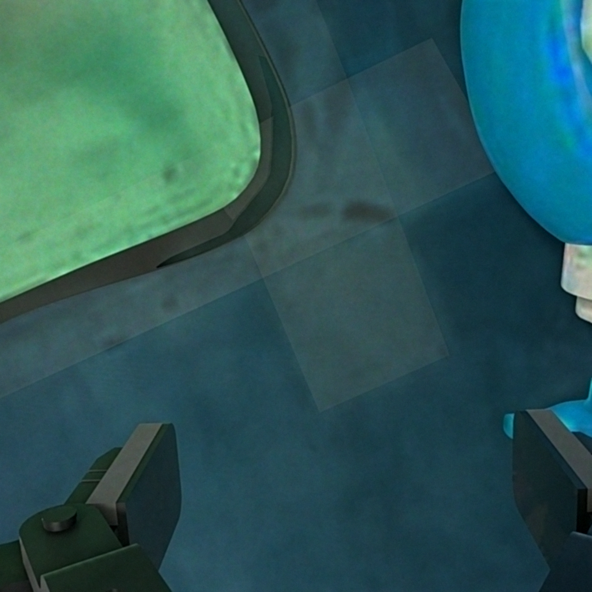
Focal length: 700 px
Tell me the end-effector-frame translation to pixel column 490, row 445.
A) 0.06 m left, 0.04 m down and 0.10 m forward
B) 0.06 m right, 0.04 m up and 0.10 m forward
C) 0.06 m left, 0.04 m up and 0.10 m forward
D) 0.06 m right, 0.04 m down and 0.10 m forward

D)

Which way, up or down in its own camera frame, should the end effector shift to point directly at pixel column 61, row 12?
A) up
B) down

A)

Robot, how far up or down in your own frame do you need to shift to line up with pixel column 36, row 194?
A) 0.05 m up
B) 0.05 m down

A)

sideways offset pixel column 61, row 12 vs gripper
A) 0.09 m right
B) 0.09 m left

B)

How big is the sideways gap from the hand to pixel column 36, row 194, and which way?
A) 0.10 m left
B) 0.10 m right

A)

